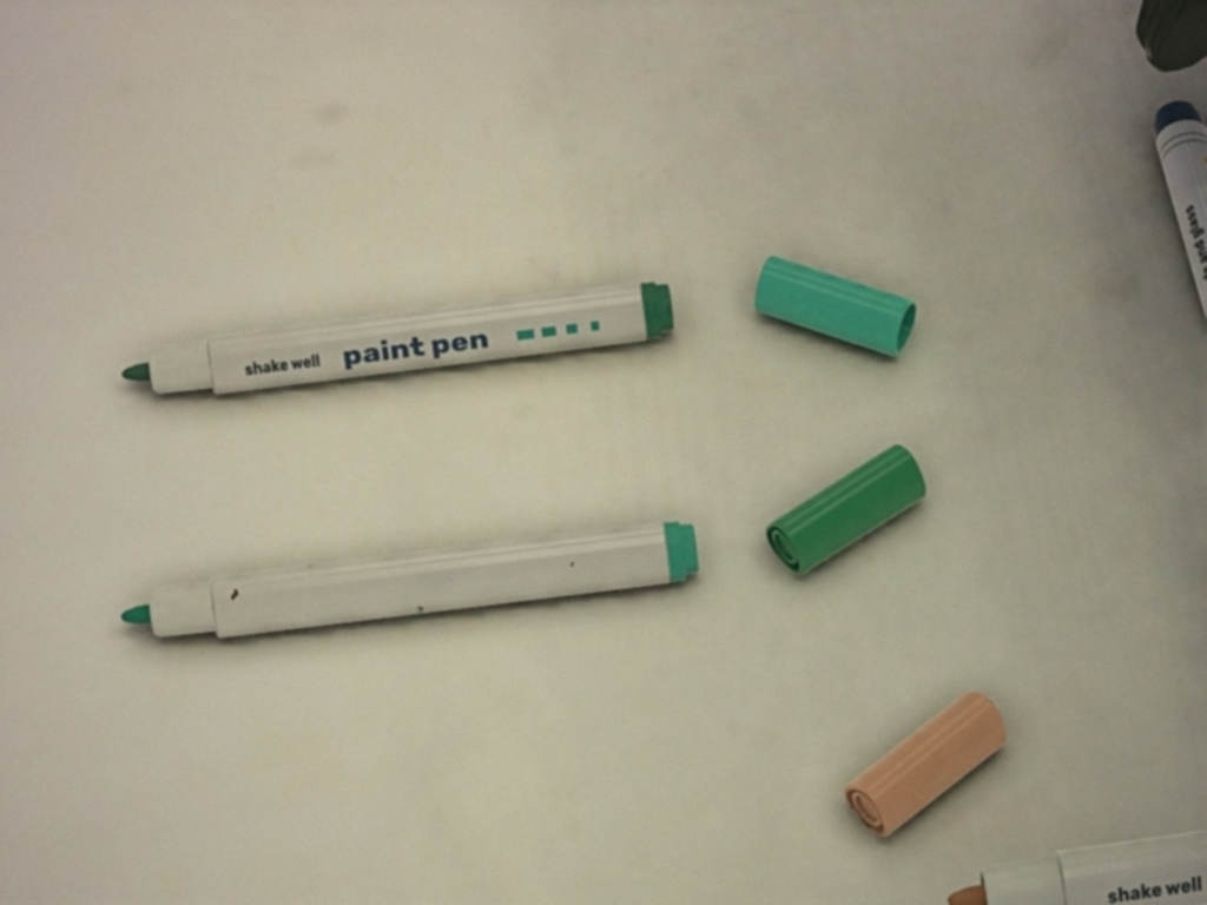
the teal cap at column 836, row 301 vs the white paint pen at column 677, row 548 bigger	the white paint pen
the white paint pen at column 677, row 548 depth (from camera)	80 cm
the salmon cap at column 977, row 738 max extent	3 cm
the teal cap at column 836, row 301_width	1 cm
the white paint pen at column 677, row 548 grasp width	1 cm
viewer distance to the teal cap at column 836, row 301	83 cm
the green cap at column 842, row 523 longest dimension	3 cm
